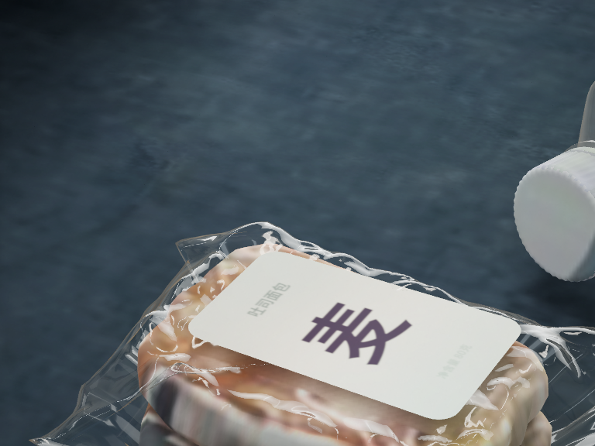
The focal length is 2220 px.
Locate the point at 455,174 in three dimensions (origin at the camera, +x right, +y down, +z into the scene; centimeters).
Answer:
(5.0, -1.5, 70.2)

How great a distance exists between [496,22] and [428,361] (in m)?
0.283

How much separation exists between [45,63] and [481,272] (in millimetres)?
186

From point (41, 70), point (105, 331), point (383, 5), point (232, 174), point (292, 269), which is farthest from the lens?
point (383, 5)

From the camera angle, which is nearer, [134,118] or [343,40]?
[134,118]

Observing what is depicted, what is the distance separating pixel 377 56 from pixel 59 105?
11.6 cm

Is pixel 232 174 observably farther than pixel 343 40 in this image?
No

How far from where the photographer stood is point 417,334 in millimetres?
548

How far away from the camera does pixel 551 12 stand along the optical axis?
808 millimetres

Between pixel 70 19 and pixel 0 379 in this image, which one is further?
pixel 70 19

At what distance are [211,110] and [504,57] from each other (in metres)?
0.112

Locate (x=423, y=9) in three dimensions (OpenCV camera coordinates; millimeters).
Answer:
(46, -77, 805)

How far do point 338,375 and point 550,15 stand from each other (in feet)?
1.011

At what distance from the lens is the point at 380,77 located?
0.757m

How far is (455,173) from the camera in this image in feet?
2.304

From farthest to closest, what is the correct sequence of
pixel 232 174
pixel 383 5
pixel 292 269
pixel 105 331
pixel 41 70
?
pixel 383 5 > pixel 41 70 > pixel 232 174 > pixel 105 331 > pixel 292 269

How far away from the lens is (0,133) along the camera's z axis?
0.710 meters

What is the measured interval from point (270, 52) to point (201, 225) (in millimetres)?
120

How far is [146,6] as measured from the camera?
795mm

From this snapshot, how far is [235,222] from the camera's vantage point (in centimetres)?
67.0

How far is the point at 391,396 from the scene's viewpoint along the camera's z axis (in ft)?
1.723

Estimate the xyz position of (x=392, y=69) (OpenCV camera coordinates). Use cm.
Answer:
(3.3, -5.3, 76.3)

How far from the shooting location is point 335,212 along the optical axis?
26.69 inches
